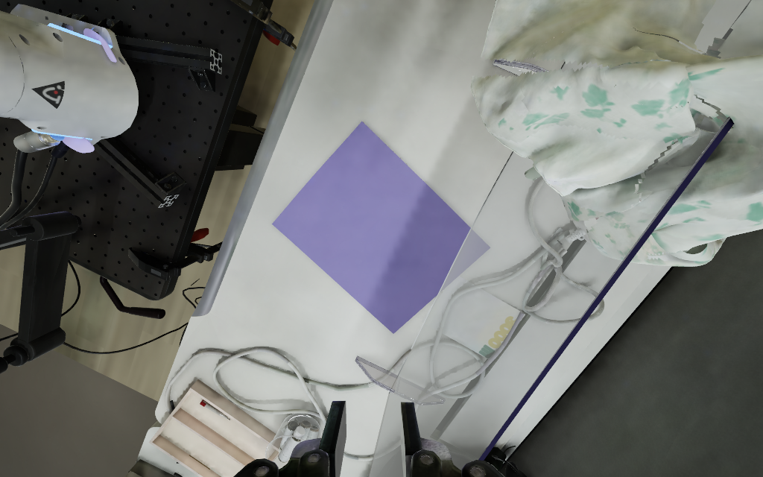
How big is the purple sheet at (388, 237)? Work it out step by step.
Real size ≈ 31.9 cm
Edge pixels: (316, 172), (441, 285)
Apparent size = sqrt((441 - 316)^2 + (285 - 172)^2) = 169 px
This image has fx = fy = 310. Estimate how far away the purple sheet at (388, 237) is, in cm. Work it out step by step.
Depth = focal length * real size / apparent size = 310 * 31.9 / 169 = 58.5 cm
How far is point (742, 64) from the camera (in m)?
0.125
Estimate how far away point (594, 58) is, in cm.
16.1
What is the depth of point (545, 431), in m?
0.657
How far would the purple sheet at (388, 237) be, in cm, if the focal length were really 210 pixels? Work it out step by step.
Depth = focal length * real size / apparent size = 210 * 31.9 / 169 = 39.6 cm
